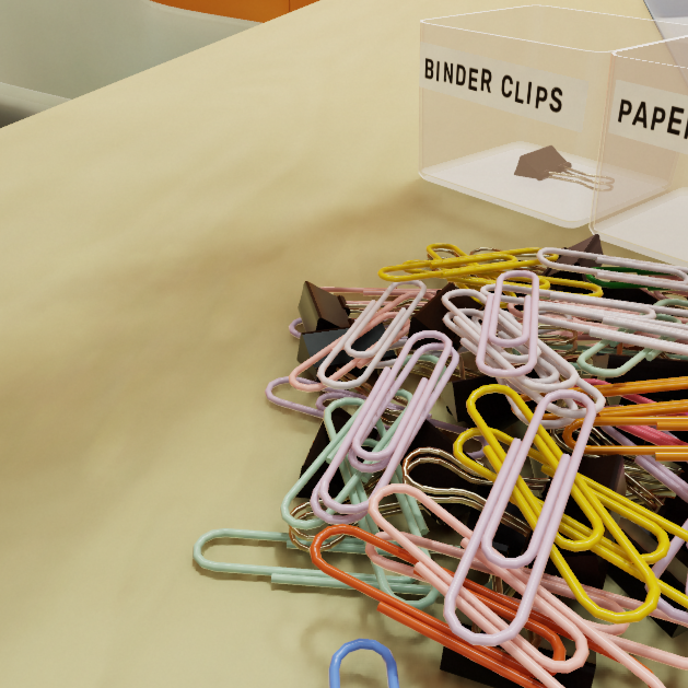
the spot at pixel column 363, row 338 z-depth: 7 in.
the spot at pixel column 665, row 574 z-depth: 5 in.
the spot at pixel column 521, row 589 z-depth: 4 in.
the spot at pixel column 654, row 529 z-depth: 4 in.
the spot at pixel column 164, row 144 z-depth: 13 in.
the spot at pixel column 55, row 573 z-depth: 5 in.
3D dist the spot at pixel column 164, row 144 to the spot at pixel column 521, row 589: 11 in.
